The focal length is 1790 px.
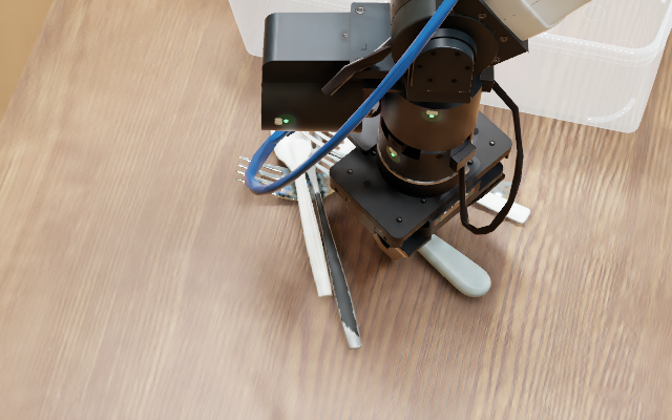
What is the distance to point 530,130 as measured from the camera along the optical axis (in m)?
1.234

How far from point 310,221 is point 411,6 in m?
0.285

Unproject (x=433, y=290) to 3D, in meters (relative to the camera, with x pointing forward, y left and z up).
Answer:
(1.166, -0.063, -0.052)

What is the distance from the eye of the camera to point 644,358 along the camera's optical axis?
1124 millimetres

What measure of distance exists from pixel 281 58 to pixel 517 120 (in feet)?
0.480

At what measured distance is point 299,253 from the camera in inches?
46.88

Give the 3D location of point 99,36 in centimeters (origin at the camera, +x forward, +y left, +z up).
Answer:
(131.6, 17.4, 12.8)

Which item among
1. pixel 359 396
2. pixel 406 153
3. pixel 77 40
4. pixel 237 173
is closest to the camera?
pixel 406 153

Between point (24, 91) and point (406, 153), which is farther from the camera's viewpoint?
point (24, 91)

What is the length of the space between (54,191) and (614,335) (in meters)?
0.396

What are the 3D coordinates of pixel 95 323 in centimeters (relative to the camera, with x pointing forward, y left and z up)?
(117.2, 15.8, -7.5)

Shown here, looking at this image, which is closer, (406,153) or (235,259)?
(406,153)

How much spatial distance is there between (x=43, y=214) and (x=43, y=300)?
0.231 feet

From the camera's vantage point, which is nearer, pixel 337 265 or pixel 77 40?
pixel 337 265

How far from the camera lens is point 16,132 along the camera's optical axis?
1270 millimetres

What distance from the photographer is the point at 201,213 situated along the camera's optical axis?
1216 millimetres

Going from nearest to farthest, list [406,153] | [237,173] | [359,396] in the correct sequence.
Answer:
[406,153] → [359,396] → [237,173]

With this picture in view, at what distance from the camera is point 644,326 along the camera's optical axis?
1.138 m

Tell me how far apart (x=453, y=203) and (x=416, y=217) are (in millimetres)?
27

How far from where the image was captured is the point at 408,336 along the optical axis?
3.763ft

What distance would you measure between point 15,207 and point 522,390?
374 mm

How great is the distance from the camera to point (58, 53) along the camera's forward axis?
4.297 feet

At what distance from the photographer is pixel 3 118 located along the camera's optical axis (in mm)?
1278
